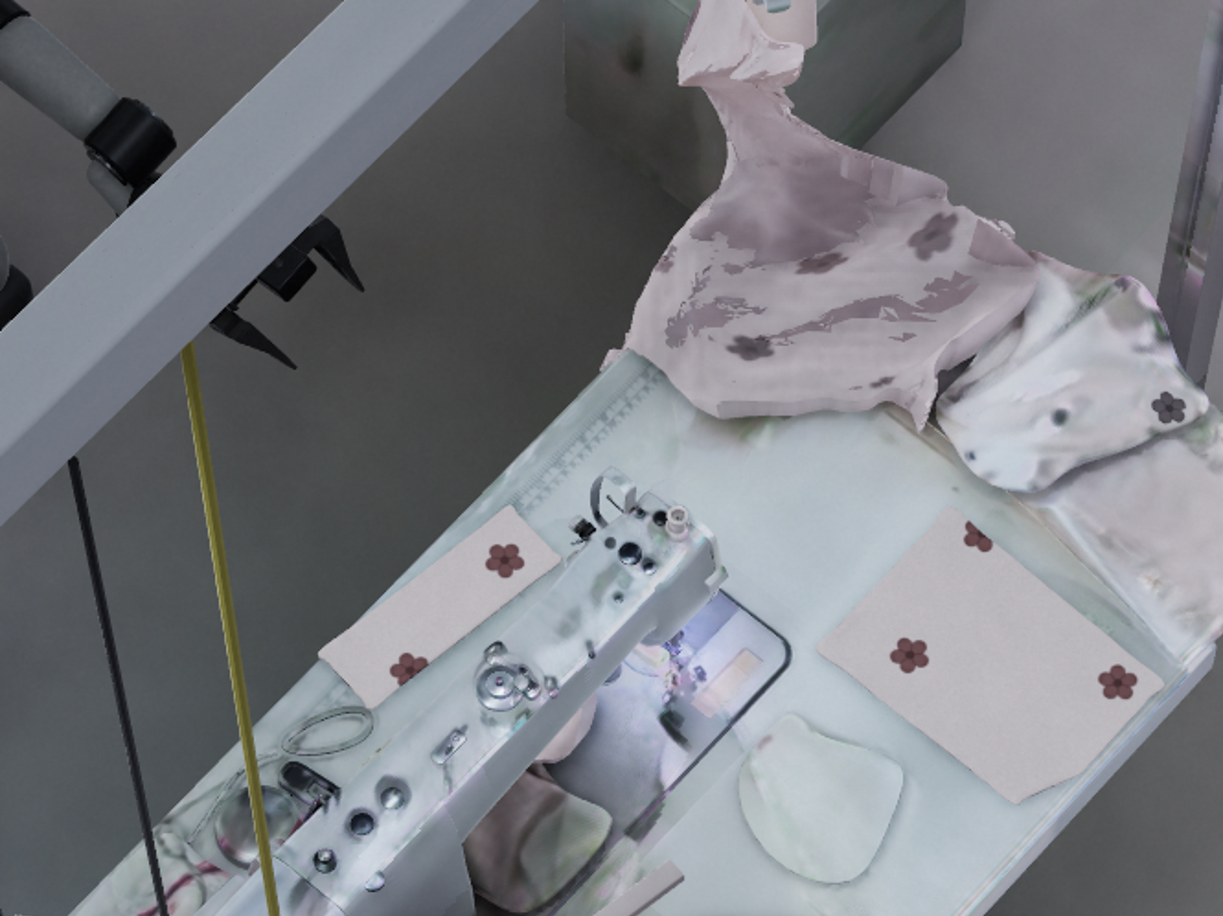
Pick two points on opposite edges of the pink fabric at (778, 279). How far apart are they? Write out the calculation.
Physical size: about 24.5 cm
Edges: (682, 227), (943, 369)
Apparent size = sqrt((943 - 682)^2 + (369 - 227)^2) = 297 px
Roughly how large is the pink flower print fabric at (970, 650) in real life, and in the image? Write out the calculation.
Physical size: about 22.7 cm
Edges: (883, 577), (1097, 755)
Apparent size = sqrt((1097 - 883)^2 + (755 - 577)^2) = 278 px
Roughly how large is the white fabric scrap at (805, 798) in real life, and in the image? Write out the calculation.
Physical size: about 12.6 cm
Edges: (740, 770), (886, 834)
Apparent size = sqrt((886 - 740)^2 + (834 - 770)^2) = 159 px
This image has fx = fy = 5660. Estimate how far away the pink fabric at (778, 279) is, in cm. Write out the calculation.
Distance = focal length * physical size / apparent size = 5660 * 24.5 / 297 = 466.9 cm
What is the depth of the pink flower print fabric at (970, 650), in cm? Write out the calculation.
Distance = focal length * physical size / apparent size = 5660 * 22.7 / 278 = 462.2 cm
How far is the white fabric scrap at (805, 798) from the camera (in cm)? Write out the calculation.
Distance = focal length * physical size / apparent size = 5660 * 12.6 / 159 = 448.5 cm
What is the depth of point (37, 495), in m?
5.422
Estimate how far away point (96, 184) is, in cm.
492.6
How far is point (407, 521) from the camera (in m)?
5.416
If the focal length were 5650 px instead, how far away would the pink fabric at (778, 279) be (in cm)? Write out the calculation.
Distance = focal length * physical size / apparent size = 5650 * 24.5 / 297 = 466.1 cm
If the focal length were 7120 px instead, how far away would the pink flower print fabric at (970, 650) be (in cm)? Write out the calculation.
Distance = focal length * physical size / apparent size = 7120 * 22.7 / 278 = 581.4 cm
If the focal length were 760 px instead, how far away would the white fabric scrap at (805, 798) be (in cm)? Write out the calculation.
Distance = focal length * physical size / apparent size = 760 * 12.6 / 159 = 60.2 cm
